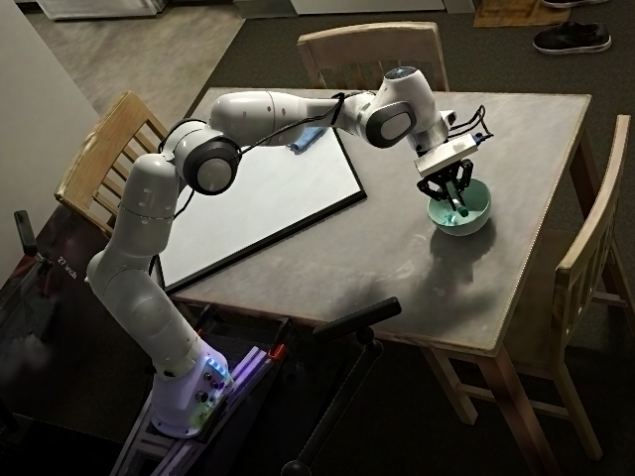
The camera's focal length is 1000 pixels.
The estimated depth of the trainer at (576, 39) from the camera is 12 feet.
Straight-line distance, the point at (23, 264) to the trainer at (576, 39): 7 feet.
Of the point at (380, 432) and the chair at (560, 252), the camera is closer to the chair at (560, 252).
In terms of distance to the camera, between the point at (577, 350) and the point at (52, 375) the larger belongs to the point at (52, 375).
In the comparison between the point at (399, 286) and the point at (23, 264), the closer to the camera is the point at (399, 286).
